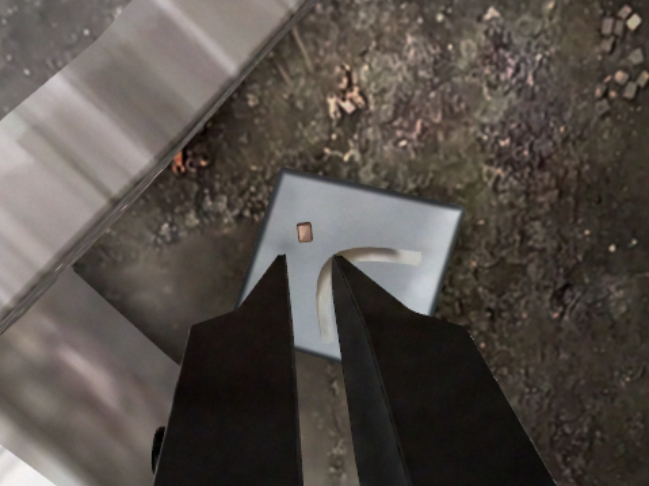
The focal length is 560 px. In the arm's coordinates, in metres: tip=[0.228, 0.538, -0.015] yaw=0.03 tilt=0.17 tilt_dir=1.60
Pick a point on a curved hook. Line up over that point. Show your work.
Curved hook: pixel (327, 326)
Going straight down, the gripper lands at: (303, 242)
Gap right in the picture ≈ 0.004 m
Gap up in the picture ≈ -0.018 m
Picture right, in the arm's axes = (cos(yaw), sin(yaw)) = (cos(0.03), sin(0.03)) = (1.000, 0.030)
Picture up, in the arm's axes = (-sin(yaw), cos(yaw)) = (-0.030, 1.000)
Move = gap right × picture right + gap up × picture up = 0.004 × (1.000, 0.030) + (-0.018) × (-0.030, 1.000) = (0.005, -0.018) m
Target = tip + move = (0.228, 0.538) + (0.005, -0.018) = (0.233, 0.520) m
Length of the move = √(0.005² + (-0.018)²) = 0.019 m
Lined up already (within 0.02 m)? 0.019 < 0.02, so yes
